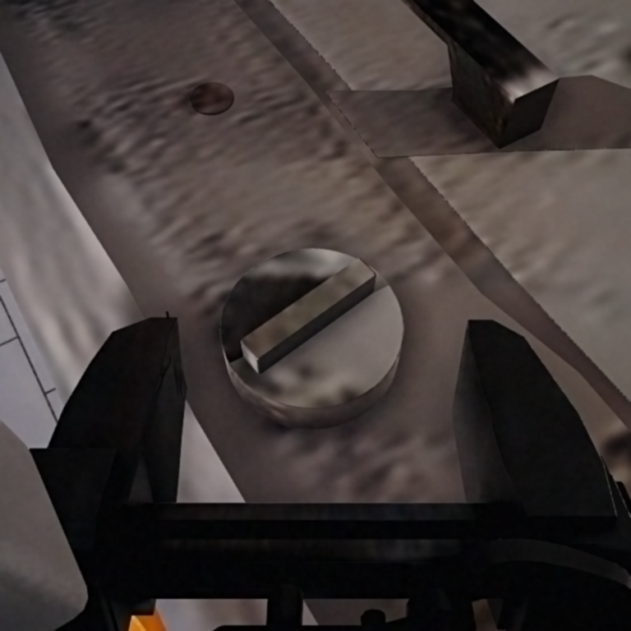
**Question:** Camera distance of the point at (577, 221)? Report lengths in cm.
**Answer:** Maybe 19.3 cm.

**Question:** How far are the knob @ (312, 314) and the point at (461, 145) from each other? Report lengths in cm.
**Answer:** Just about 8.4 cm.

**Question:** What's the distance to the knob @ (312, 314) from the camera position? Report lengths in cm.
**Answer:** Its depth is about 15.4 cm.

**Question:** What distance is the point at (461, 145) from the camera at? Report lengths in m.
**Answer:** I'd say 0.206 m.

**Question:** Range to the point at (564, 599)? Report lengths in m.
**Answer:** Maybe 0.088 m.

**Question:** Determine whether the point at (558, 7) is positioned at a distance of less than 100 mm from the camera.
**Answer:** no

